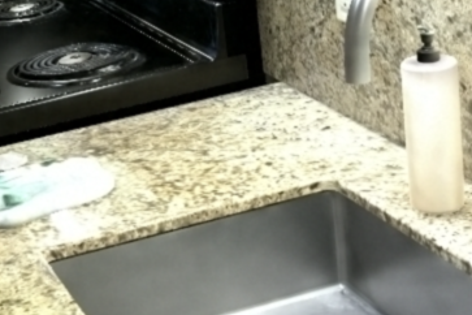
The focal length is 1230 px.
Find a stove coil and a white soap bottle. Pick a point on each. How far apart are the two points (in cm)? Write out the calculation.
Stove coil: at (82, 55), depth ≈ 202.9 cm
White soap bottle: at (427, 95), depth ≈ 136.1 cm
Difference in the image plane ≈ 38.0 cm
Depth difference = 202.9 - 136.1 = 66.8 cm
Total distance = √(difference in the image plane² + depth difference²) = √(38.0² + 66.8²) = 76.9 cm
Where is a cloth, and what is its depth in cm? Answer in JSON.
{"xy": [30, 203], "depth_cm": 157.3}
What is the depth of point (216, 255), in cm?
153.2
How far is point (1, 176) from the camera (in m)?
1.671
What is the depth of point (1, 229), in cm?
153.9
